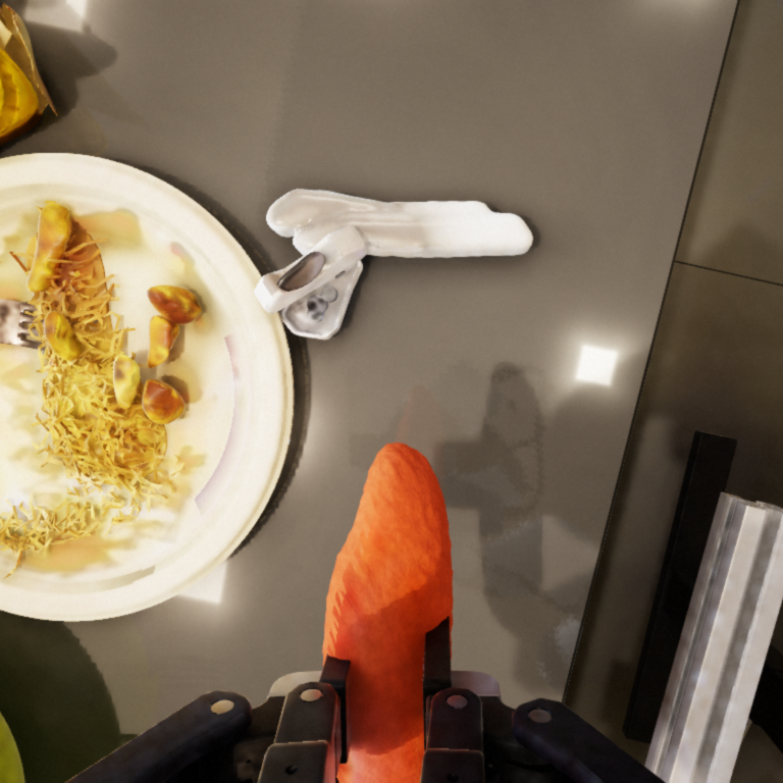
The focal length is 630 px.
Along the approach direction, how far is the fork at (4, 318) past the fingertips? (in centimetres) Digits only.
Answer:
13.5
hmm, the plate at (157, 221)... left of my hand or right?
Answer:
left
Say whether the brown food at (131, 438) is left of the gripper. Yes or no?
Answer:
Yes
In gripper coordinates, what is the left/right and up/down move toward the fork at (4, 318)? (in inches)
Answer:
left 7.9 and up 4.1
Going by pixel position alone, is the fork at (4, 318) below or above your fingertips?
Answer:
Above
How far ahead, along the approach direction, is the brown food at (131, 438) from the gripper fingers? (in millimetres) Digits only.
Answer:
129
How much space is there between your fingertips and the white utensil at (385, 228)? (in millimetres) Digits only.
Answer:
187
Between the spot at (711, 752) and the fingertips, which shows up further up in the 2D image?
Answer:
The fingertips
